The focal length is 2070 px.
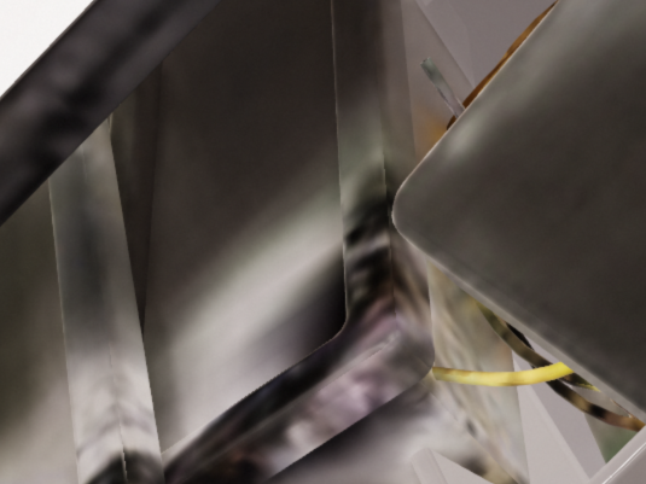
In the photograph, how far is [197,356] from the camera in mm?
868

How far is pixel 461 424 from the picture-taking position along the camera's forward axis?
81.1 cm

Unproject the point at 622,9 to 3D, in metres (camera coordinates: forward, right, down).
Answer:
(0.394, 0.057, -0.044)

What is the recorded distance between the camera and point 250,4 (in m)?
1.056

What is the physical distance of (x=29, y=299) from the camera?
95.2 centimetres

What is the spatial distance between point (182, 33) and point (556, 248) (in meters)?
0.341

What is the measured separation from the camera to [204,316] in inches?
34.87

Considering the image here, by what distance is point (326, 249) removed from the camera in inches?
33.43

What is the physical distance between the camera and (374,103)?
87.9 cm

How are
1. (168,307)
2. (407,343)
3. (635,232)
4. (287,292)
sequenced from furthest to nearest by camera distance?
(168,307) > (287,292) > (407,343) > (635,232)

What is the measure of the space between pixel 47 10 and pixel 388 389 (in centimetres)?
19.0

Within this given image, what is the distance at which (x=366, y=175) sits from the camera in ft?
2.765

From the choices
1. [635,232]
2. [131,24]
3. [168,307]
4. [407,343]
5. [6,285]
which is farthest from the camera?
[6,285]

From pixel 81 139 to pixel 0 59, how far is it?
0.041 meters

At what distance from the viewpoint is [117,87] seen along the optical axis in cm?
68.6

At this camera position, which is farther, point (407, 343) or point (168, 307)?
point (168, 307)

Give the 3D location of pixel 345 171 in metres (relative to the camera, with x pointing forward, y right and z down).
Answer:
(0.857, 0.010, -0.029)

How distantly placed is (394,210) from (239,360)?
440mm

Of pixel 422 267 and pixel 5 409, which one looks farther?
pixel 5 409

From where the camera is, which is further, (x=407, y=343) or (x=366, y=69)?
(x=366, y=69)

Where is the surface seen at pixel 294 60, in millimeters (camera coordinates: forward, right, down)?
(980, -14, -86)

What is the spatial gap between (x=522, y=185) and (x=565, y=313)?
0.131 ft

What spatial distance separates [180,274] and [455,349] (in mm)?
147
